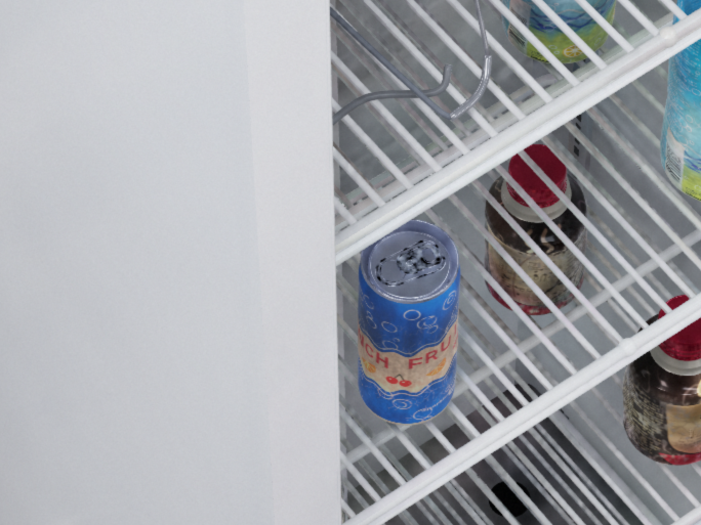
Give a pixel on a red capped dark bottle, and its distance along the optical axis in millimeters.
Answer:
(676, 399), 2121 millimeters

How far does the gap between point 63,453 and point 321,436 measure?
356 mm

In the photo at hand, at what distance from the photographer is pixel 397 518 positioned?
270.1 cm

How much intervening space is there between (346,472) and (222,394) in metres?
1.016

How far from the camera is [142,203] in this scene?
1573 millimetres

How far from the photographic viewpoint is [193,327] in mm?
1610

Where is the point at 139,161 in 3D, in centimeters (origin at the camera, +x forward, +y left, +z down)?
(154.3, 9.4, -4.5)

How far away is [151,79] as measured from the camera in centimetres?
146.8

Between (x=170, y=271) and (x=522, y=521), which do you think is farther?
(x=522, y=521)

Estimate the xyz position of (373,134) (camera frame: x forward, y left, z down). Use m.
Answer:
(2.336, -0.016, -0.087)

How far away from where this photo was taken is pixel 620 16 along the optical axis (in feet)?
7.462

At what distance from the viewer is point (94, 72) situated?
60.26 inches

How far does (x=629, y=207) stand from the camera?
2.422 metres

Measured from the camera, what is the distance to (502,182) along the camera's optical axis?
2.193m

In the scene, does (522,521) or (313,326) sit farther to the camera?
(522,521)

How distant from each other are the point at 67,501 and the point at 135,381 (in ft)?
0.941

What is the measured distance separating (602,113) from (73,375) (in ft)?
2.109
